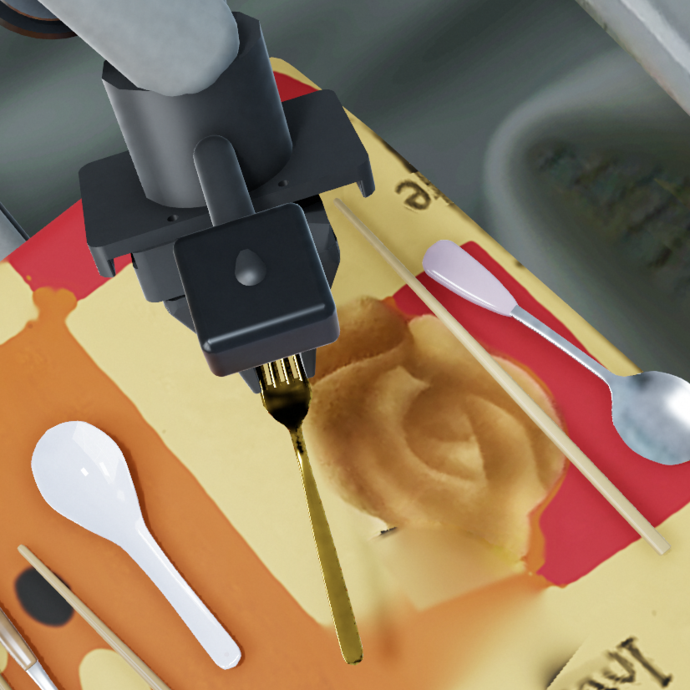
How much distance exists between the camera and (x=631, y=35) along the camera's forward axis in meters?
1.129

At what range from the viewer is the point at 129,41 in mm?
382

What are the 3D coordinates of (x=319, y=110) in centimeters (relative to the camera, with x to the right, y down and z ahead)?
(-1.0, -8.7, 46.7)

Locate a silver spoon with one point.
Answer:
(651,419)

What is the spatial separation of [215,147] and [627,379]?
0.265 meters

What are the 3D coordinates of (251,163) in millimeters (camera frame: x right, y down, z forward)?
(-32, -62, 426)

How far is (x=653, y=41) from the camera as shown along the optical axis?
3.625ft

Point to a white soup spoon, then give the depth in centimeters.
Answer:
(77, 454), 58.7 centimeters

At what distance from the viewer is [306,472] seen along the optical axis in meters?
0.503

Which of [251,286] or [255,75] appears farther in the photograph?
[255,75]

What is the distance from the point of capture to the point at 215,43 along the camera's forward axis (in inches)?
15.64

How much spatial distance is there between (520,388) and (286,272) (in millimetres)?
246

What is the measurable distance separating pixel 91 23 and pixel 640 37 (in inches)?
32.80

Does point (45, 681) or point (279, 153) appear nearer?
point (279, 153)

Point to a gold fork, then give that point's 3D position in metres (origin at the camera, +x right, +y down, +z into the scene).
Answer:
(291, 401), at (-0.022, 0.023, 0.513)

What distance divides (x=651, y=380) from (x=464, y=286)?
3.87 inches

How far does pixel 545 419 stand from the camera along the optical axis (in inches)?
23.09

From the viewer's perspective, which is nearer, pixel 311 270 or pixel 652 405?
pixel 311 270

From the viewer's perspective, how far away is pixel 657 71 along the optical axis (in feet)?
3.708

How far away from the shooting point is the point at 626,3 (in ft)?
3.620
